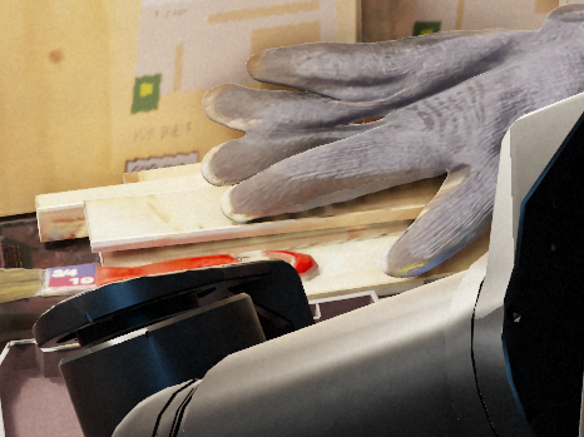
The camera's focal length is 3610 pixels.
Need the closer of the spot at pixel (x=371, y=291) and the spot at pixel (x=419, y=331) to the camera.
The spot at pixel (x=419, y=331).
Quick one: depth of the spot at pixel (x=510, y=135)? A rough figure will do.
1.2 m.
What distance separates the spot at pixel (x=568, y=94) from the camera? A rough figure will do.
1.7 m.
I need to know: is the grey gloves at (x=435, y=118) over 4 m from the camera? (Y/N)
N.
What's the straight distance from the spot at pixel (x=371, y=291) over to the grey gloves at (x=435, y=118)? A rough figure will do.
0.1 m.
